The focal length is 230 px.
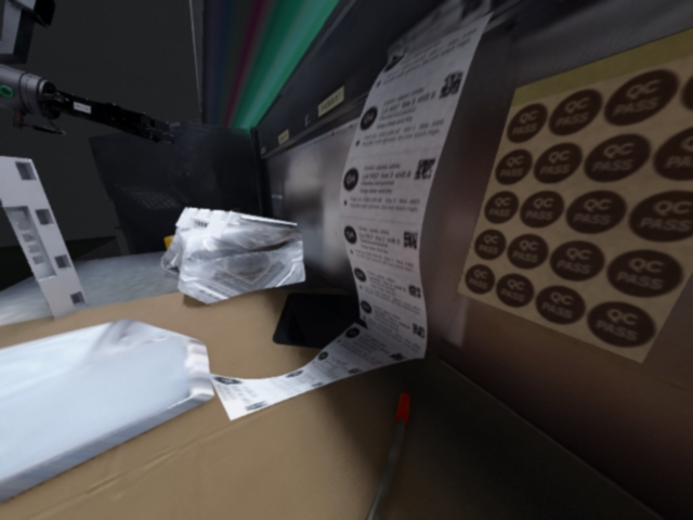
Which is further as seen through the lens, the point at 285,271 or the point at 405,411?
the point at 285,271

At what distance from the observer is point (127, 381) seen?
20.6 centimetres

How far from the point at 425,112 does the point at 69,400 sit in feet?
1.188

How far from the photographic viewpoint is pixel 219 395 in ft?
0.660

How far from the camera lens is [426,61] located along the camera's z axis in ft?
0.544

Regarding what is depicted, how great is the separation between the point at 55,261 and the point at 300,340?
0.383 m

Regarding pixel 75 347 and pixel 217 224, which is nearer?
pixel 75 347

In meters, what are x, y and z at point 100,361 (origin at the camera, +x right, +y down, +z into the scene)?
(-0.252, 0.104, 0.233)

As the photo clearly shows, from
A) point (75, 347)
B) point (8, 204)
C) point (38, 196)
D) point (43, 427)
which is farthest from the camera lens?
point (38, 196)

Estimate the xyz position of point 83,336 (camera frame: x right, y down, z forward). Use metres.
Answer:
(-0.315, 0.092, 0.274)

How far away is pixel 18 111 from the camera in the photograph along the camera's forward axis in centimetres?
34.3

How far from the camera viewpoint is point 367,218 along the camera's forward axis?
0.676ft

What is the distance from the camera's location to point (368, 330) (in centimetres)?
28.9

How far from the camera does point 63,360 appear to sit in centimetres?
23.6

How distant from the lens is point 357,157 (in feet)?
0.672

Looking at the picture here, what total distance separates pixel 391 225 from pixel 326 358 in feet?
0.509

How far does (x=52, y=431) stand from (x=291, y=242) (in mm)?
320
